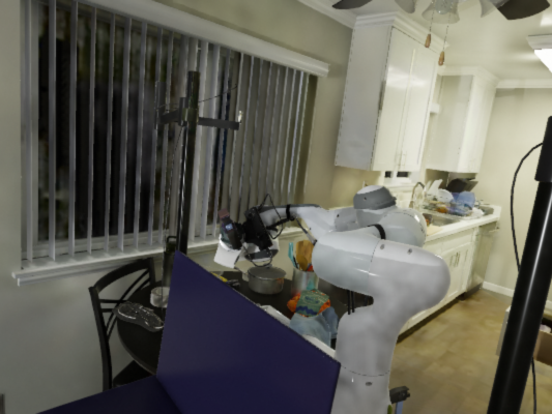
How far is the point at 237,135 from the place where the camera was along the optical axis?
7.744 ft

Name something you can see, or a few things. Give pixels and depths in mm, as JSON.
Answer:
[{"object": "chair", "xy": [121, 379], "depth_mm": 1609}, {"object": "saucepan", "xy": [265, 289], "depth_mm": 1952}, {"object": "vertical blinds", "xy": [264, 127], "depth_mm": 2422}]

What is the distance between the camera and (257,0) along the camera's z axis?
2162 millimetres

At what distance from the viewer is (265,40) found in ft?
7.436

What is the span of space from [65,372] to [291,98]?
197.6cm

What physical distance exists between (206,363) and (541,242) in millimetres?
468

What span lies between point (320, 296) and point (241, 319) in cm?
138.9

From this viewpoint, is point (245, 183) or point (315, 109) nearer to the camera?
point (245, 183)

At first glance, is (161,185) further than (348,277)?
Yes

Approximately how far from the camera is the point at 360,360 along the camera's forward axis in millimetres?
726

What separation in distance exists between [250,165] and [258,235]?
132.3 cm

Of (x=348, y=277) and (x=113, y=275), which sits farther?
(x=113, y=275)

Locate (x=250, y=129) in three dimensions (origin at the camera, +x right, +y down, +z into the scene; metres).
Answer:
(-0.161, -0.478, 2.408)

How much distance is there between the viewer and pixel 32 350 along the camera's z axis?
1.654m

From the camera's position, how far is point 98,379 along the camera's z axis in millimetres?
1916

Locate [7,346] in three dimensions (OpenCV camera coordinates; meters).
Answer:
(-1.104, 0.573, 1.577)

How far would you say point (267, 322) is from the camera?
49.0 cm

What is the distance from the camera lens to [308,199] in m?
2.882
